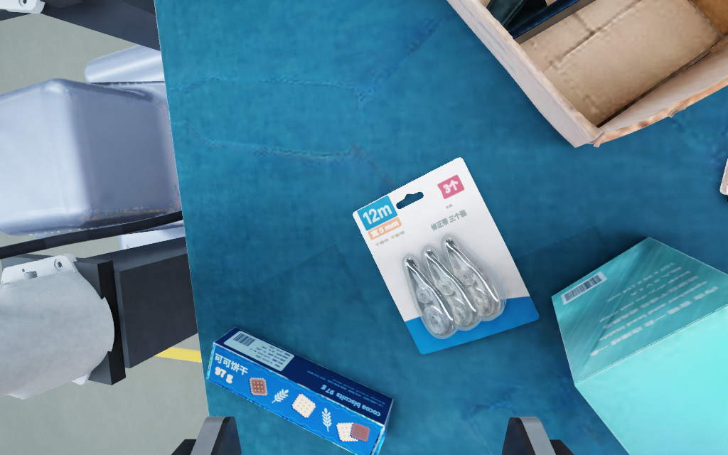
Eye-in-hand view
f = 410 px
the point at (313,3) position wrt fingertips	left 5 centimeters, up 13 centimeters and forward 38 centimeters
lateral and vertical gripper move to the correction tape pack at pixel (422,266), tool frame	right 5 centimeters and down 10 centimeters
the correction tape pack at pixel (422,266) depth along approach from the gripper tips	25 centimeters
